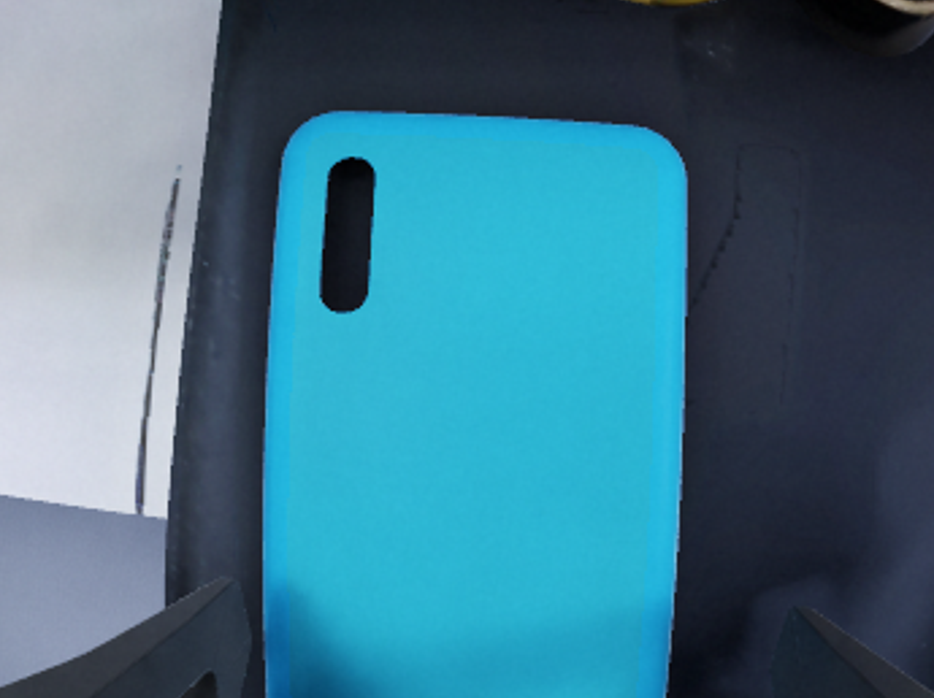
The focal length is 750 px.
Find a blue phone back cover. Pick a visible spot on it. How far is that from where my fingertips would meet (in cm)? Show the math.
Where the fingertips would meet: pixel (512, 633), depth ≈ 10.6 cm
Blue phone back cover: pixel (396, 626), depth ≈ 11.6 cm
Forward = object depth − fingertip depth = 11.6 − 10.6 = 1.0 cm
Right of the fingertips ≈ -1.9 cm
Down from the fingertips ≈ 0.3 cm
Distance = √(forward² + right² + down²) = √(1.0² + (-1.9)² + 0.3²) = 2.2 cm
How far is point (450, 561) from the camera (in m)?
0.12
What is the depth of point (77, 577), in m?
1.00
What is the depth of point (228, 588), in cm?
10.0
